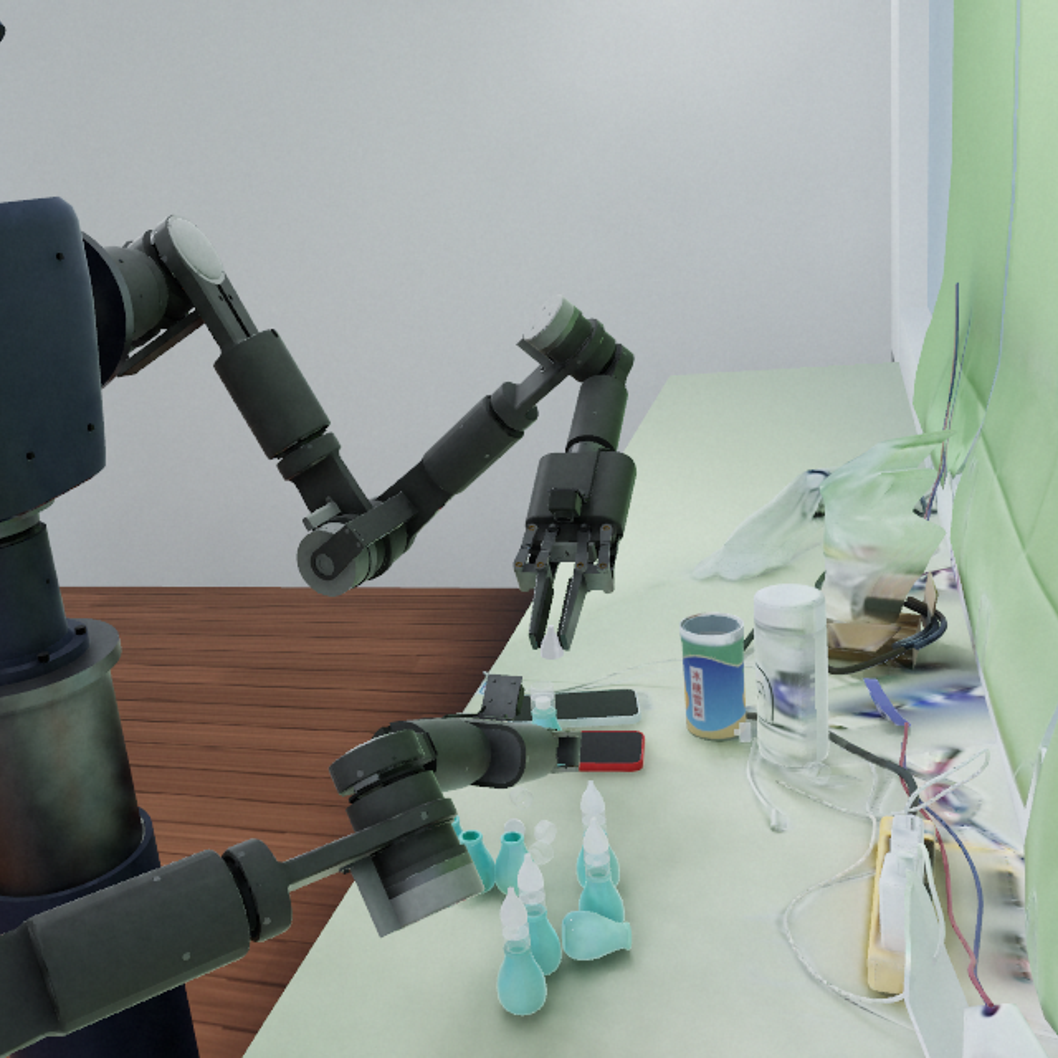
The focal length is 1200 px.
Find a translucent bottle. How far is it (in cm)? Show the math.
Position in the image: (784, 721)
Edges: (757, 696), (827, 695)
Apparent size = √((827 - 757)² + (696 - 695)²) = 70 px
Real size ≈ 6.6 cm
Distance from the camera = focal length × real size / apparent size = 1200 × 6.6 / 70 = 113.1 cm
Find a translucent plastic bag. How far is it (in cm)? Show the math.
Position in the image: (872, 485)
Edges: (824, 519), (945, 529)
Apparent size = √((945 - 824)² + (529 - 519)²) = 121 px
Real size ≈ 13.2 cm
Distance from the camera = focal length × real size / apparent size = 1200 × 13.2 / 121 = 130.9 cm
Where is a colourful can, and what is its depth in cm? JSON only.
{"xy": [711, 671], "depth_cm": 123.3}
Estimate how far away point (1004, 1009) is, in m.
0.731
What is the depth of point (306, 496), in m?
1.340
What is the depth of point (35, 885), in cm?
106.5
